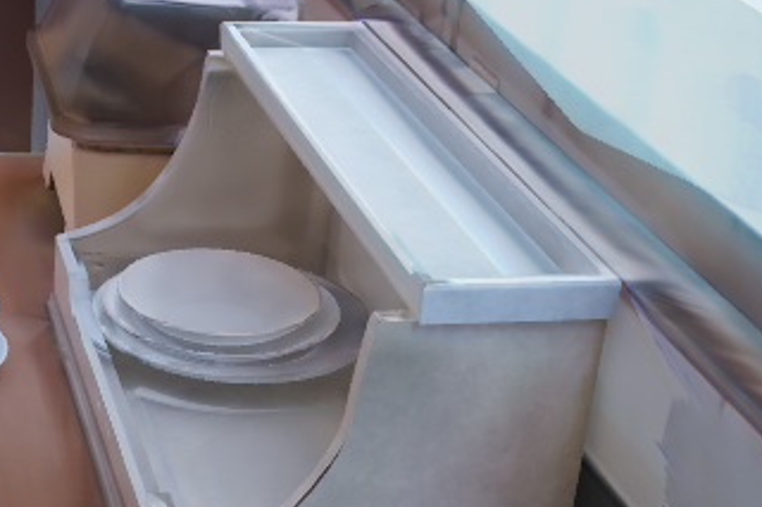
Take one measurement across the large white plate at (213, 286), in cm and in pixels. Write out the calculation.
Real size ≈ 18.0 cm
Edges: (119, 297), (320, 297)
Apparent size = 320 - 119 = 201 px
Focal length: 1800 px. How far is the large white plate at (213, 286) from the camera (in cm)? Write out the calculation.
Depth = focal length × real size / apparent size = 1800 × 18.0 / 201 = 161.2 cm
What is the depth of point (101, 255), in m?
1.688
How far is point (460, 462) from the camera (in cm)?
119.5
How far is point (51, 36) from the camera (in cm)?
187.0
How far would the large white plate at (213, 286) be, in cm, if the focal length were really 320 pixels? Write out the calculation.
Depth = focal length × real size / apparent size = 320 × 18.0 / 201 = 28.7 cm
